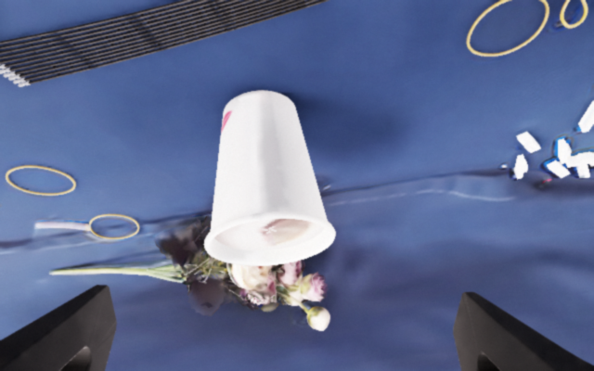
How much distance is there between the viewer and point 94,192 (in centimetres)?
35.7

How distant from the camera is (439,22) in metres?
0.240

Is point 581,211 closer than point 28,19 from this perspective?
No

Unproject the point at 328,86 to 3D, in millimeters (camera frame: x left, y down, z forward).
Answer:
(-19, -61, 276)

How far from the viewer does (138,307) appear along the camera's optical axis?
52.6 centimetres

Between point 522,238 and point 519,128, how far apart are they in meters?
0.158

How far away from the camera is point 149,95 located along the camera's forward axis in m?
0.265

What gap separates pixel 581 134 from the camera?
35.8 centimetres

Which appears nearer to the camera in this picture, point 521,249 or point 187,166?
point 187,166

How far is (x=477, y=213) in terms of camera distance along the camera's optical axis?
44.0cm

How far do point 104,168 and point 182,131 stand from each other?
2.93 inches

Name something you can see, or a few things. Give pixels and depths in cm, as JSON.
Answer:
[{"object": "artificial flower bouquet", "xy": [207, 270], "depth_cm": 37.7}, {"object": "white paper cup", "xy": [265, 161], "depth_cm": 23.9}, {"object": "small white block", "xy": [532, 143], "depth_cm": 34.8}]

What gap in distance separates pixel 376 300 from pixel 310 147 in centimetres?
23.0

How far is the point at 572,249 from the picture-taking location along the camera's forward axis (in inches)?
17.65

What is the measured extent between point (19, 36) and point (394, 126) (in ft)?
0.758

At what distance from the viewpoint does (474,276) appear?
465 millimetres

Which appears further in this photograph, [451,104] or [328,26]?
[451,104]

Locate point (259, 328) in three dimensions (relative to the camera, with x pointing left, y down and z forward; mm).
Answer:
(43, 163, 513)
